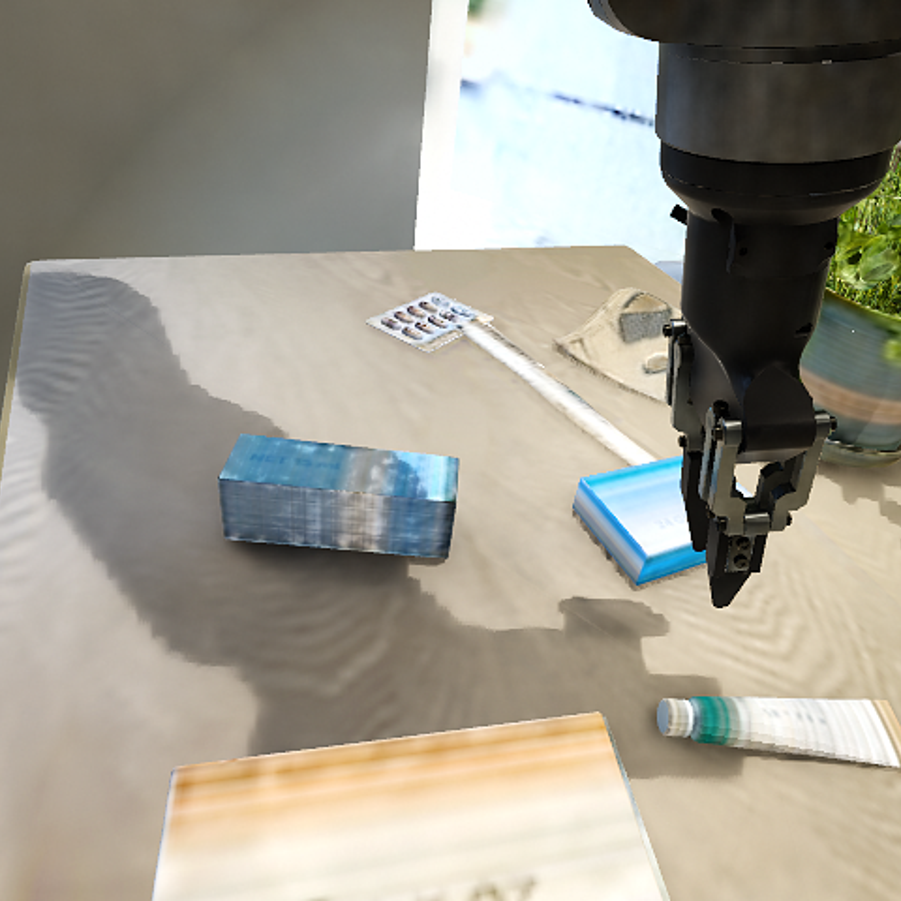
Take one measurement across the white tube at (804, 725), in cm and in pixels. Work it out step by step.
Actual size ≈ 2.8 cm
Opposite edges: (801, 754), (808, 698)
Size in the image = √((808 − 801)² + (754 − 698)²) = 56 px
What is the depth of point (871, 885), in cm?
28.3
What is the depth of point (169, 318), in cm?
53.4
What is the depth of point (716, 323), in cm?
23.7
